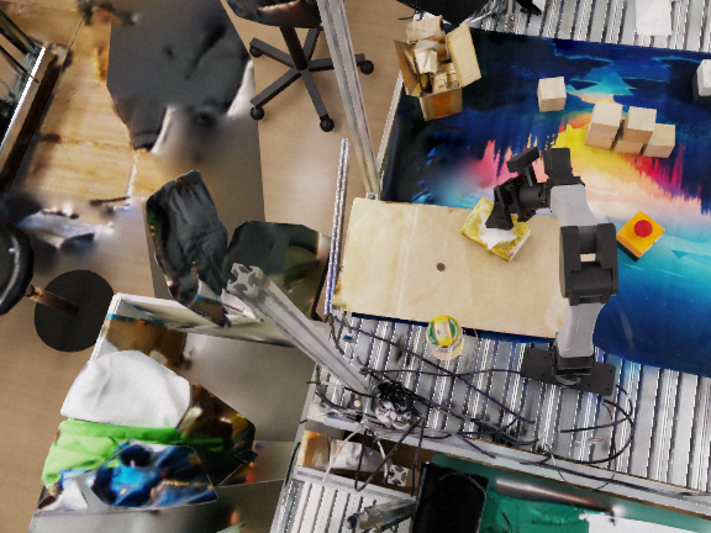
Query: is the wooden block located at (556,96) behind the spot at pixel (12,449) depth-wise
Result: nope
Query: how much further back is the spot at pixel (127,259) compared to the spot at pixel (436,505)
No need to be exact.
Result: 118 cm
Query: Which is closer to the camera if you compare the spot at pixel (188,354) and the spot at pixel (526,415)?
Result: the spot at pixel (526,415)
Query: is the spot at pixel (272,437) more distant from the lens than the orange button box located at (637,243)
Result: yep
